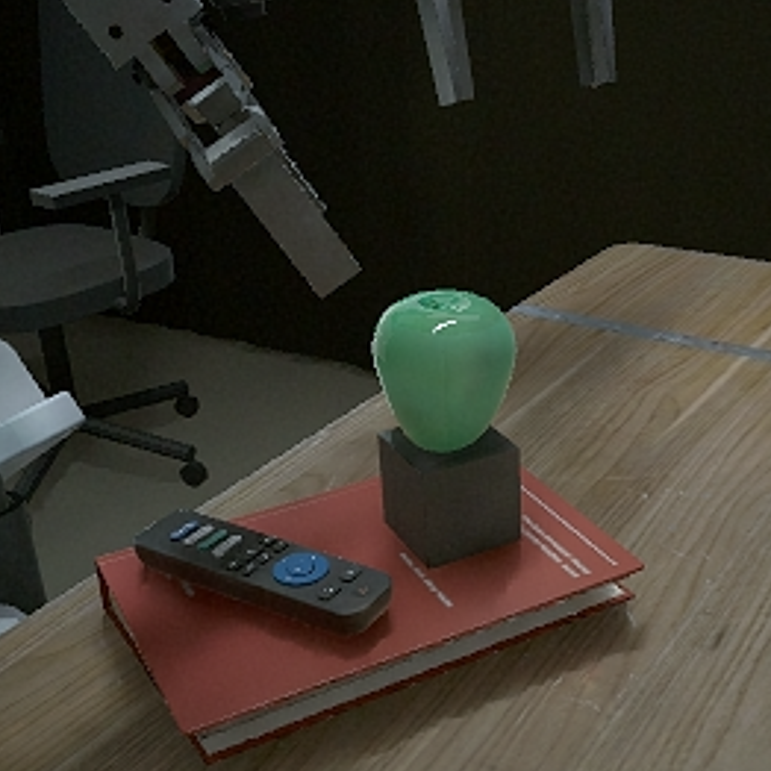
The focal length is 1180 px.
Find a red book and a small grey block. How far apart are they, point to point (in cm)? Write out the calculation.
Red book: at (231, 704), depth ≈ 50.3 cm
Small grey block: at (428, 507), depth ≈ 57.7 cm
Difference in the image plane ≈ 11.1 cm
Depth difference = 57.7 − 50.3 = 7.4 cm
Distance = √(difference in the image plane² + depth difference²) = √(11.1² + 7.4²) = 13.3 cm
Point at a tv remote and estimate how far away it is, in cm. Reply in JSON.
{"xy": [178, 537], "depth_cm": 58.7}
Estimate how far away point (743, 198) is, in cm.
238.6
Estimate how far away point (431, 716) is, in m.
0.549
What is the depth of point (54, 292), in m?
2.273
